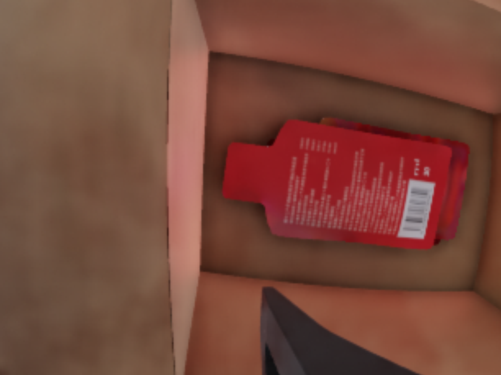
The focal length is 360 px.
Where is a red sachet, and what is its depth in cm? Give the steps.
Pixel: (320, 177)
Edges: (324, 240), (343, 127)
Size in pixels = sqrt((343 - 324)^2 + (240 - 127)^2) = 115 px
Actual size: about 6.6 cm
Depth = focal length * actual size / size in pixels = 360 * 6.6 / 115 = 20.7 cm
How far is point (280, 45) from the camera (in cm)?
18.6
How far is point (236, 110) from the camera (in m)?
0.222
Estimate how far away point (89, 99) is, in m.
0.067
